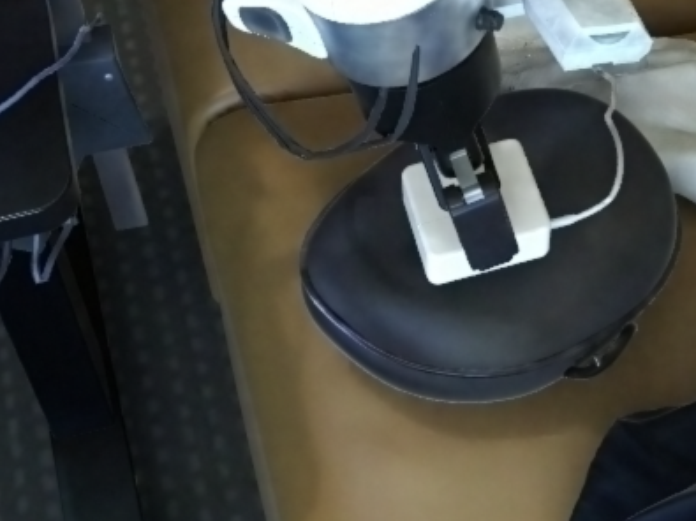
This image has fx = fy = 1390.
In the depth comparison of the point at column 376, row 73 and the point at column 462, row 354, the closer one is the point at column 376, row 73.
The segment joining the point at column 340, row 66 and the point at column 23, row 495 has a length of 82.7 cm.
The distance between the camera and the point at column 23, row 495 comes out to 135.4 cm.
